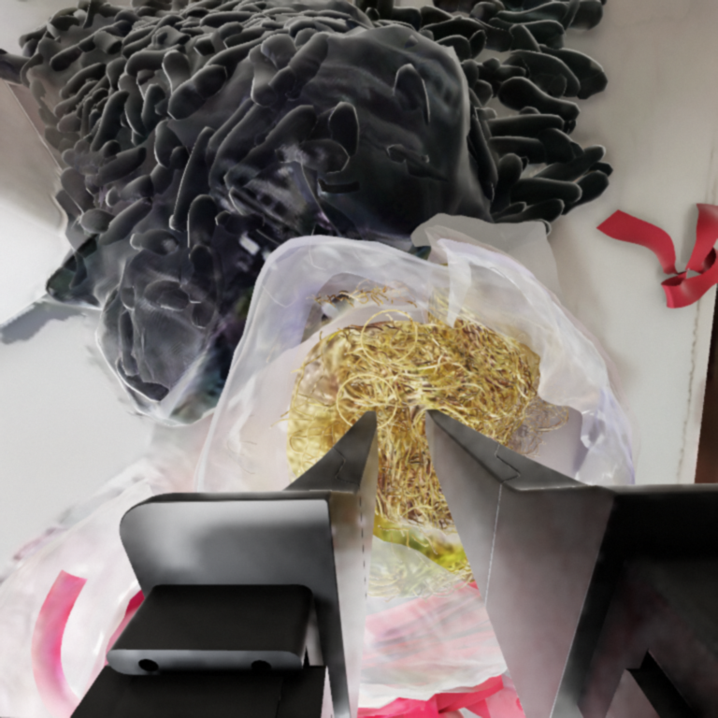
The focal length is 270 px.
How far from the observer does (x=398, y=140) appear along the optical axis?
143mm

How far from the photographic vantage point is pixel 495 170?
0.20 meters

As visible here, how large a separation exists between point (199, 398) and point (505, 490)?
0.609ft

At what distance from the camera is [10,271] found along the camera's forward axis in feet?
0.62

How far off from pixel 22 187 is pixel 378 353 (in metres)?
0.25

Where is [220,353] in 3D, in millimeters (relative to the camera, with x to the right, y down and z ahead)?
(-89, -3, 172)

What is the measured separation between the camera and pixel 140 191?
17.1 centimetres

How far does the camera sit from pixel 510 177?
20.5cm

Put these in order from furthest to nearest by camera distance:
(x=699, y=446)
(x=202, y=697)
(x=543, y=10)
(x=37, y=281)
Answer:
1. (x=699, y=446)
2. (x=543, y=10)
3. (x=37, y=281)
4. (x=202, y=697)

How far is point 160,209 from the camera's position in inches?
6.54

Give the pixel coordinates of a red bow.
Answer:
[636,227]

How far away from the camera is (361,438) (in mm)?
78

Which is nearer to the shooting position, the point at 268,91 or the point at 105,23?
the point at 268,91

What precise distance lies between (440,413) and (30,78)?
44.1cm

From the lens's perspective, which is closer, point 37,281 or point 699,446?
point 37,281

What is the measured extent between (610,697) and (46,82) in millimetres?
464

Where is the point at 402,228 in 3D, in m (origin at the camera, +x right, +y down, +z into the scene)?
(0.025, -0.076, 0.154)

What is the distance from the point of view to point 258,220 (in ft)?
0.50
